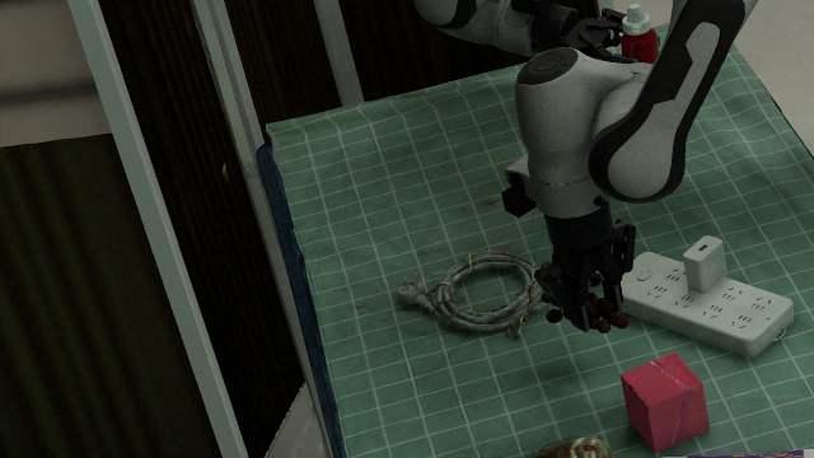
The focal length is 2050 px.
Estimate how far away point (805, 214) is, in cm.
264.6
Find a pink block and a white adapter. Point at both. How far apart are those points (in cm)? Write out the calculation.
Pink block: pixel (655, 405), depth ≈ 228.9 cm
White adapter: pixel (706, 266), depth ≈ 248.7 cm
Offset across the image ≈ 17.4 cm
Depth offset = 248.7 - 228.9 = 19.8 cm
Distance = √(offset across the image² + depth offset²) = √(17.4² + 19.8²) = 26.4 cm
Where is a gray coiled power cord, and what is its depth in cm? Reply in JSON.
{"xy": [450, 316], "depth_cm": 259.8}
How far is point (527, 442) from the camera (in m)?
2.389
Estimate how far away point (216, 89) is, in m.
3.184
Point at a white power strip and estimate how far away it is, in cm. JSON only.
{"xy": [664, 295], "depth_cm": 251.7}
